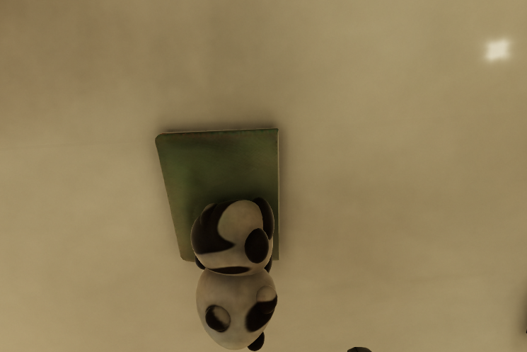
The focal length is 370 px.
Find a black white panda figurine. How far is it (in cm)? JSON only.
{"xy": [246, 243], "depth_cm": 13.0}
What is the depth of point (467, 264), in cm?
18.6
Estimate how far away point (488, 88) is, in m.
0.129
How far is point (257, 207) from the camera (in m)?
0.137
